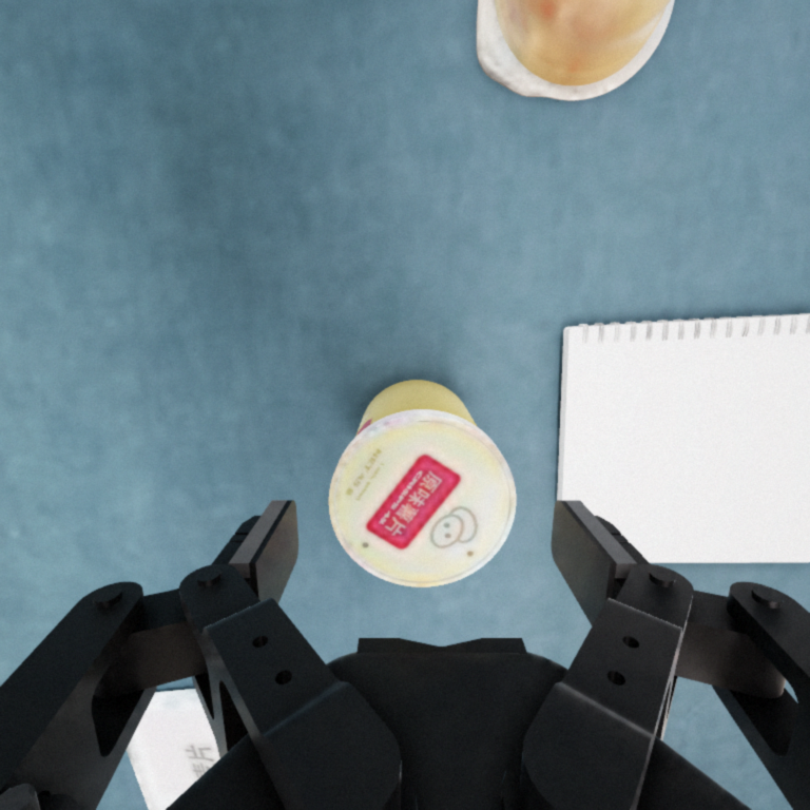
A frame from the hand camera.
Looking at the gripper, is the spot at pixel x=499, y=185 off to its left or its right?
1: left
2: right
2
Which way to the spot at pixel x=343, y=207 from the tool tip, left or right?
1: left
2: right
1
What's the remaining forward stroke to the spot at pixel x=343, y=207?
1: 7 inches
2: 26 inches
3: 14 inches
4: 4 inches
4
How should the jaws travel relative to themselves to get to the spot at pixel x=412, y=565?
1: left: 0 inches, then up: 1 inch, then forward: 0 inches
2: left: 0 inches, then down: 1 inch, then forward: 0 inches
2
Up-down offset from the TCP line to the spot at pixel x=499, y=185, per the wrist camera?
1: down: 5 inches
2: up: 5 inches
2
